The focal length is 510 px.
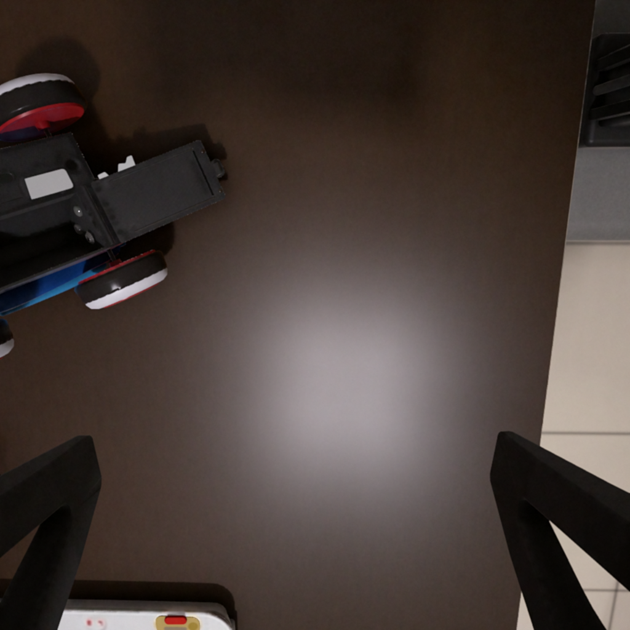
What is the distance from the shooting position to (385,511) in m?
0.35

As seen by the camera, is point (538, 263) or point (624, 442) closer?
point (538, 263)

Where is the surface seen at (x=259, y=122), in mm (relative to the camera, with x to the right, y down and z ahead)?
(-31, -109, 287)

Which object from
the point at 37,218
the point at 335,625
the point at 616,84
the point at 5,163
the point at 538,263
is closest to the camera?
the point at 5,163

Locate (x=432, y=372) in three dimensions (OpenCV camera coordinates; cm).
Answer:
(7.5, 3.7, 32.4)

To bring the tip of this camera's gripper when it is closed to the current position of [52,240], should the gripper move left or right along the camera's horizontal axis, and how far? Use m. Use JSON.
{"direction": "left", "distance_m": 0.135}

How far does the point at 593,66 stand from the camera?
0.75m

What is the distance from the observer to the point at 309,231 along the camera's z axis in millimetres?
302

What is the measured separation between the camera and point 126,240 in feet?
0.86

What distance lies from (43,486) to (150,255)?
186 mm

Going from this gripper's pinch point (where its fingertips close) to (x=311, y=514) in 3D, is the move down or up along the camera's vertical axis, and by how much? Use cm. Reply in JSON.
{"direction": "down", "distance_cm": 10.7}

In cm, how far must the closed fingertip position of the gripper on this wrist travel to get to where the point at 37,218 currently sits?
21.0

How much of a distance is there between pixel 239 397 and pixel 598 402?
113.6cm

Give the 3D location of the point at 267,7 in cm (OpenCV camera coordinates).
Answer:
(-2.6, -16.5, 27.1)

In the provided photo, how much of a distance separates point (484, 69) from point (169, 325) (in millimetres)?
236

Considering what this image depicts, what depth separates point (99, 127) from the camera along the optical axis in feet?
0.95

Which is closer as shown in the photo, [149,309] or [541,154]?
[541,154]

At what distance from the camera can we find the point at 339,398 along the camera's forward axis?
0.33 metres

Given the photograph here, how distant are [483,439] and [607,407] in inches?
41.35

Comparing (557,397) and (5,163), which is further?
(557,397)

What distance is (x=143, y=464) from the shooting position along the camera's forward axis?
0.34 metres

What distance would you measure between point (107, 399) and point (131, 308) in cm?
6.6

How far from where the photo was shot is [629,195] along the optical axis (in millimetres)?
874

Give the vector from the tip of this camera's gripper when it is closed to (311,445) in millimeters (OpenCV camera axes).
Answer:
(1, 55, 224)

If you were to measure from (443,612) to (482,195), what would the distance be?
29.9 centimetres

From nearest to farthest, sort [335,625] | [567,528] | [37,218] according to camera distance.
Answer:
[567,528]
[37,218]
[335,625]

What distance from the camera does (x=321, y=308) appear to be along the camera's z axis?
1.031 feet
